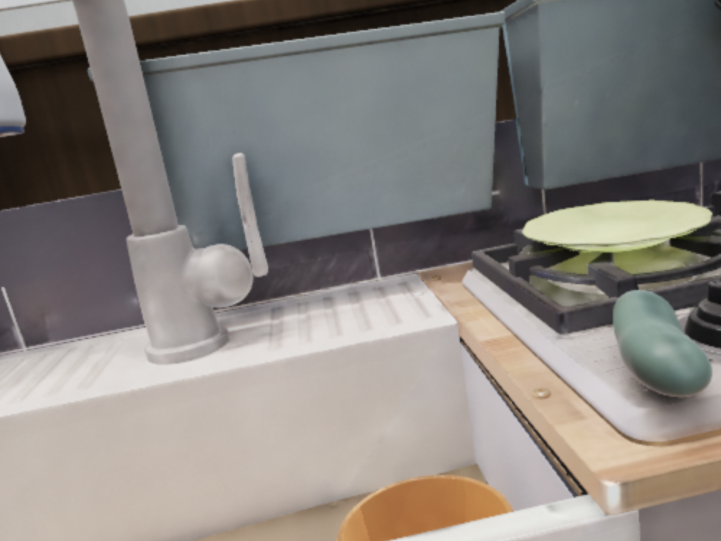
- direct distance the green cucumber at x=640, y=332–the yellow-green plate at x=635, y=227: 14.8 cm
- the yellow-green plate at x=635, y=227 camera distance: 33.1 cm
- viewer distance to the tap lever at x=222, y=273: 35.0 cm
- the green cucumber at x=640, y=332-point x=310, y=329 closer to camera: the green cucumber at x=640, y=332
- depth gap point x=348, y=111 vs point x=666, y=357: 18.9 cm
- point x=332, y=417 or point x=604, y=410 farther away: point x=332, y=417
